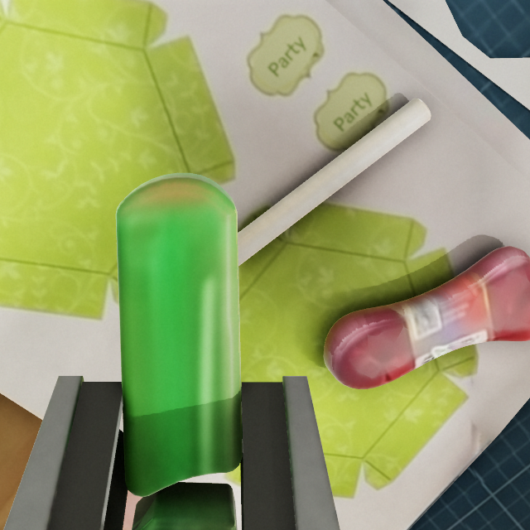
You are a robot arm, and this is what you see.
Relative to the hand, does the paper sheet seen at 428,65 fall on the left or right?
=> It's right for the paper sheet seen at 428,65.
Gripper needs to go left or right to reach the white glue stick?
=> Looks like right.
How far forward of the tool tip is the white glue stick, along the tool axis?
=> Around 5.5 inches to go.
How far does the hand have to reach forward to get level with the paper sheet seen at 428,65?
=> The paper sheet seen at 428,65 is 7.3 inches ahead.
